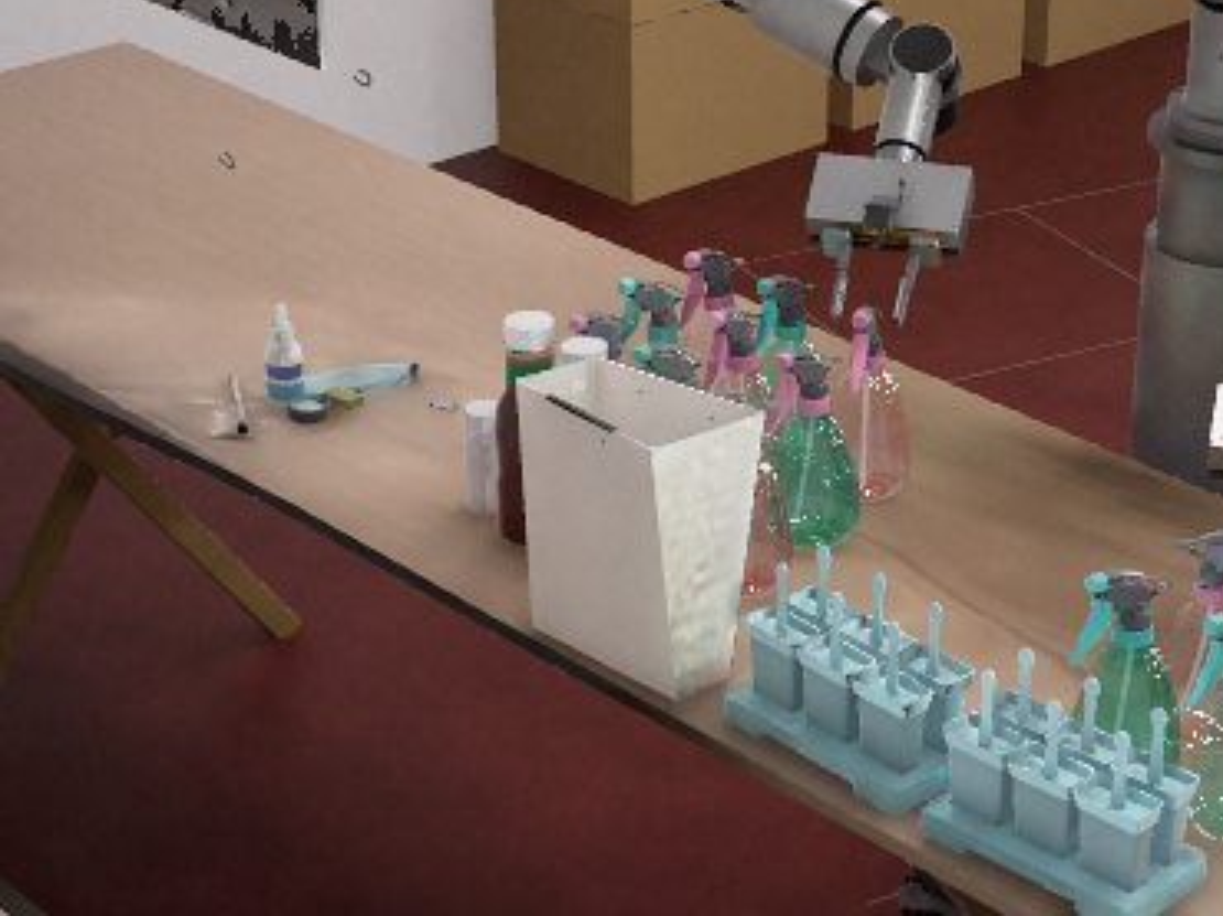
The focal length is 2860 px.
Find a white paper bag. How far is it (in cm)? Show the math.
Pixel: (639, 586)
Endpoints: (605, 663), (645, 370)
Size in the image = sqrt((645 - 605)^2 + (663 - 370)^2) = 296 px
Real size: about 24.8 cm
Depth = focal length * real size / size in the image = 2860 * 24.8 / 296 = 239.6 cm
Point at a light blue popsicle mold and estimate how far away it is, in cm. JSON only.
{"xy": [870, 785], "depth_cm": 221.7}
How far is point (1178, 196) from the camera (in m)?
2.76
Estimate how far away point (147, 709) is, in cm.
374.1
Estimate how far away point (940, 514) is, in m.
2.67
